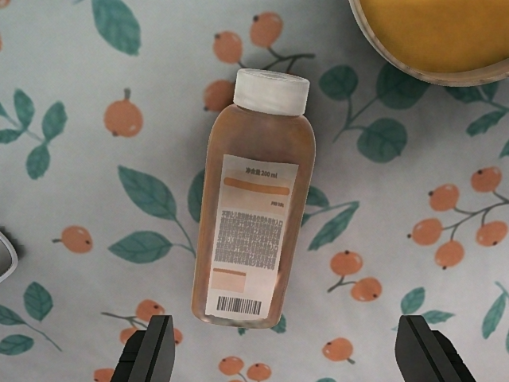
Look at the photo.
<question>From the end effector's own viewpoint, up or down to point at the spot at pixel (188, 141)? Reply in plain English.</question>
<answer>Pointing the TCP at the spot at pixel (188, 141) means moving it in the image up.</answer>
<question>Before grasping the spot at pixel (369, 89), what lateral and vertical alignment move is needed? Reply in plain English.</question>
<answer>Relative to where the gripper currently aims, the spot at pixel (369, 89) lies 5.9 cm to the right and 7.4 cm up.</answer>
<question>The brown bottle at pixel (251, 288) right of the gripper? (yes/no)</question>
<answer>no</answer>
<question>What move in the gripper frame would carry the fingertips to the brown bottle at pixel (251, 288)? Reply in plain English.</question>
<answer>In the gripper frame, the offset from the fingertips to the brown bottle at pixel (251, 288) is 1.4 cm to the left, 4.4 cm down and 8.5 cm forward.</answer>
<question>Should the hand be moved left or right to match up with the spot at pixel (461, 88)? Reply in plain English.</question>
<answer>Measured against the claw, the spot at pixel (461, 88) lies right.</answer>
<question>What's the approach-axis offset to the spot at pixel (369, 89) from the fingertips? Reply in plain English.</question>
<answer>Projected onto the approach axis, the distance from the fingertips to the spot at pixel (369, 89) comes to 12.3 cm.</answer>
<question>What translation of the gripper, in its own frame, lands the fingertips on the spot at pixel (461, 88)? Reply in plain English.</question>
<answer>The hand-frame displacement from the fingertips to the spot at pixel (461, 88) is 11.6 cm to the right, 7.5 cm up and 12.3 cm forward.</answer>
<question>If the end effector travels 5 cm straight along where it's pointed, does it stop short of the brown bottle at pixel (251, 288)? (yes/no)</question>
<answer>yes</answer>
